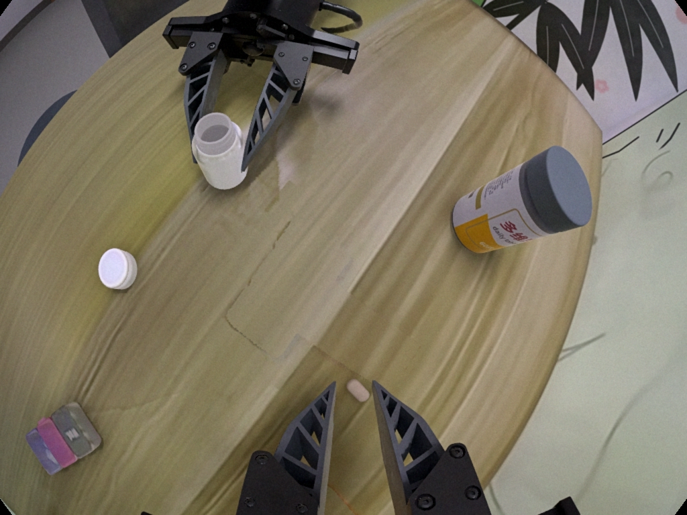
| the grey screw cap near (x=550, y=189) camera distance (centimeters) | 12.7 |
| the small white bottle near (x=225, y=148) or the spot at pixel (x=631, y=279) in front | small white bottle near (x=225, y=148) |
| the spot at pixel (x=549, y=165) depth from viewpoint (centimeters) | 12.7 |
| camera depth of the spot at pixel (x=616, y=184) (centimeters) | 27.7 |
| camera range to the spot at pixel (x=588, y=99) (centimeters) | 33.2 |
